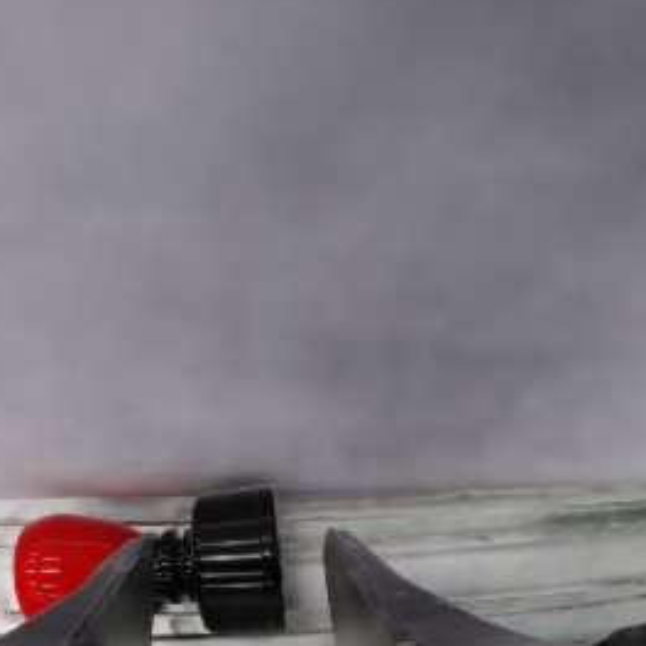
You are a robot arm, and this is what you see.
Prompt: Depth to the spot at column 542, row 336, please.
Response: around 85mm

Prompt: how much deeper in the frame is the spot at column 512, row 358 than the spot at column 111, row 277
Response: around 25mm

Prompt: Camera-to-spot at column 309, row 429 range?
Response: around 116mm

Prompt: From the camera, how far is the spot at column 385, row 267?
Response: around 69mm

